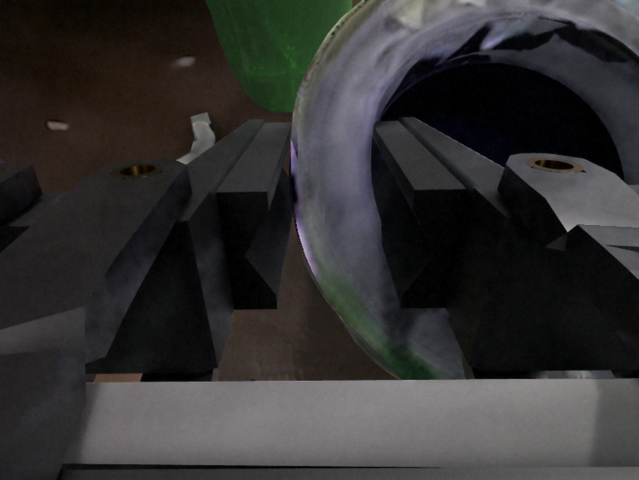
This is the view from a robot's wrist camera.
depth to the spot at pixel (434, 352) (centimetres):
7.9
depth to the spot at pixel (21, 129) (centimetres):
24.5
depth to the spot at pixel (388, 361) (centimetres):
7.7
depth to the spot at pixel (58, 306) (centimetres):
2.1
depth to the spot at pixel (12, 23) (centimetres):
25.2
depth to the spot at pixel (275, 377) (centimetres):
22.7
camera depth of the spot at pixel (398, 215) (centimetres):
7.7
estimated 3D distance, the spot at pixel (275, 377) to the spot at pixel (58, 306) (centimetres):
22.2
